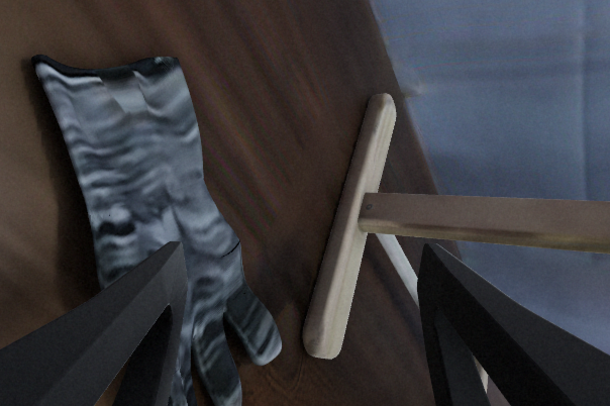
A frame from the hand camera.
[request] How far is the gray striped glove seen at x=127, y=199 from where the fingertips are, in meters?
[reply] 0.095 meters.
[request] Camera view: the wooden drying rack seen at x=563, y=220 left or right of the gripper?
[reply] Right.
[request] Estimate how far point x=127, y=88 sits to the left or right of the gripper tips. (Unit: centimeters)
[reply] Left 6.9 centimeters.
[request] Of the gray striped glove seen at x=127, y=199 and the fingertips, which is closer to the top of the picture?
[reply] The gray striped glove seen at x=127, y=199.
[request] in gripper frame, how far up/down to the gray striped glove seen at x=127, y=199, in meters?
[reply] Down 0.026 meters.
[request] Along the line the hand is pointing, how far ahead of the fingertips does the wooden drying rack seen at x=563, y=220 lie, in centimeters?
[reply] 14.2 centimeters.
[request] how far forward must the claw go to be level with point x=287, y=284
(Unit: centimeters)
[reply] 13.2 centimeters.
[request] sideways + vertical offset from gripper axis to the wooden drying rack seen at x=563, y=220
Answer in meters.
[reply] Right 0.149 meters / down 0.093 meters.
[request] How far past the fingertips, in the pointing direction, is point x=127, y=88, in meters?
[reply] 0.096 meters.
